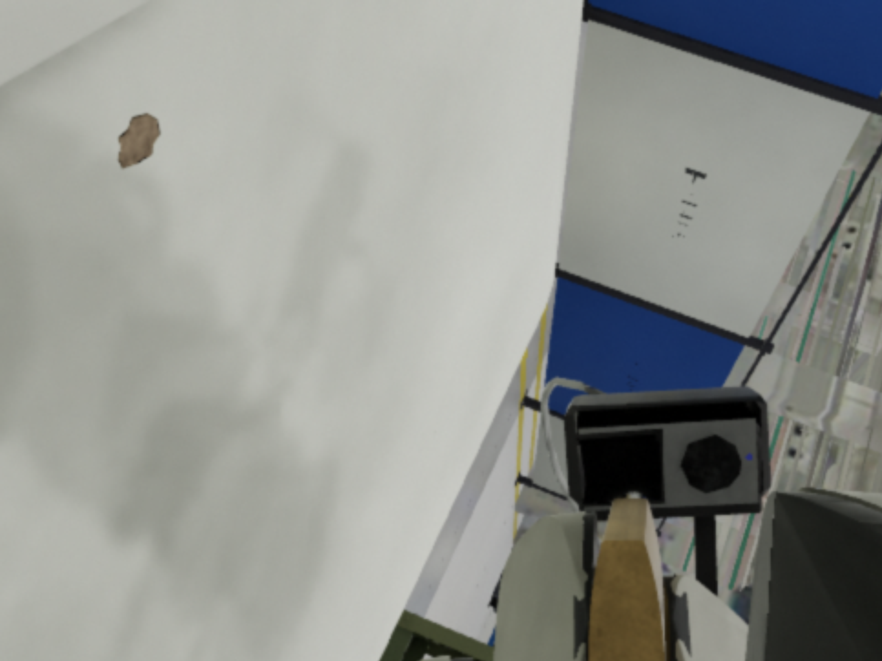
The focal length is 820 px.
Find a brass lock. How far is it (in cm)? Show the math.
Pixel: (618, 585)
Opposite edges: (588, 641), (664, 639)
Size in pixels = √((664 − 588)² + (641 − 639)²) = 76 px
Physical size ≈ 1.2 cm
Depth = focal length × physical size ÷ size in pixels = 820 × 1.2 ÷ 76 = 12.9 cm
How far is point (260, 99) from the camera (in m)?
0.234
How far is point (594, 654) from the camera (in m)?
0.127
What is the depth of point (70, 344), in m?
0.196
